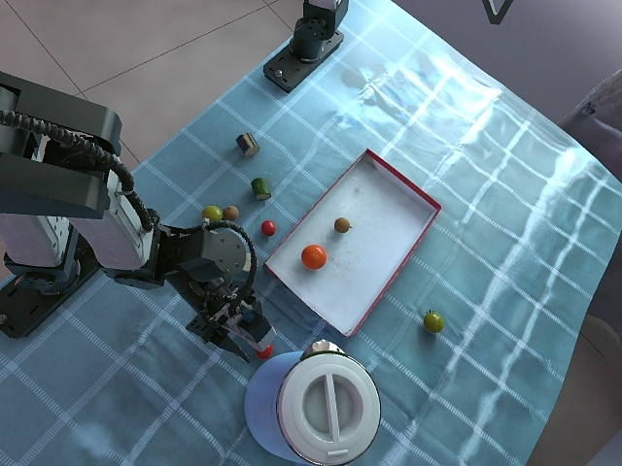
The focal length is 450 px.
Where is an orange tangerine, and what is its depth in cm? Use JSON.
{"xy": [311, 256], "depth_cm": 74.2}
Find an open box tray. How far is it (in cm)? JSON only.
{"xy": [382, 190], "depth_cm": 86.2}
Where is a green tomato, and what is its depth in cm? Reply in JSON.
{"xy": [436, 324], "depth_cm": 75.2}
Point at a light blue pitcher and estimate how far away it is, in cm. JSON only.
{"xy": [299, 427], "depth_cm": 46.6}
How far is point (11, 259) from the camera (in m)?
0.511
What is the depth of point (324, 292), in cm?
76.2
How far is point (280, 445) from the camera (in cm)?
50.1
